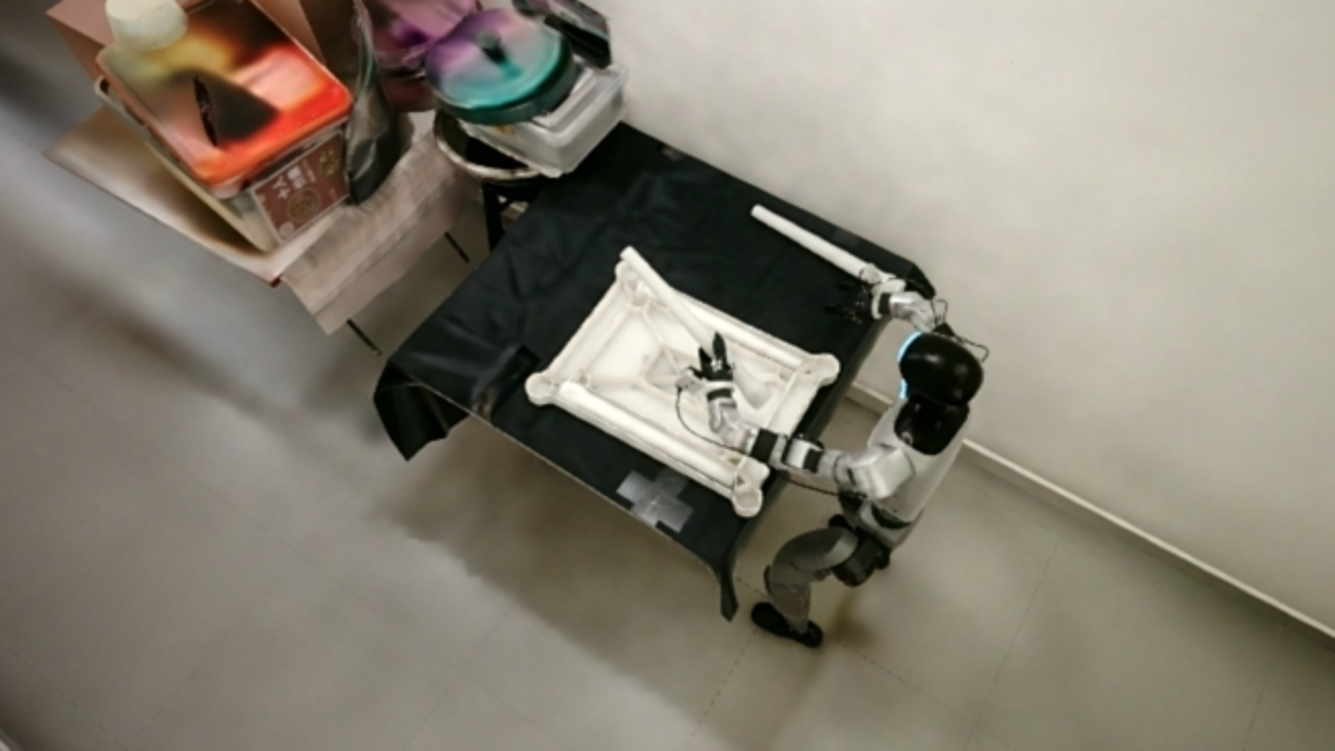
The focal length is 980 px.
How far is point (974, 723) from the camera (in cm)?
253.9
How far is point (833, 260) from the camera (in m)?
2.390
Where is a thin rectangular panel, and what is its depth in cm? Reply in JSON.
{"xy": [588, 29], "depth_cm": 236.6}
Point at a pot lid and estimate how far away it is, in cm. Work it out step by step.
Pixel: (490, 72)
Edges: (446, 112), (549, 26)
Size in pixels = sqrt((549 - 446)^2 + (112 - 26)^2) = 134 px
True size: about 33.4 cm
Depth = focal length * true size / size in pixels = 980 * 33.4 / 134 = 244.3 cm
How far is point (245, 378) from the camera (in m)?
3.117
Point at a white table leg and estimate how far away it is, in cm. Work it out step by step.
Pixel: (658, 286)
Edges: (625, 249), (712, 345)
Size in pixels = sqrt((712 - 625)^2 + (345 - 249)^2) = 130 px
True size: about 26.4 cm
Depth = focal length * true size / size in pixels = 980 * 26.4 / 130 = 199.0 cm
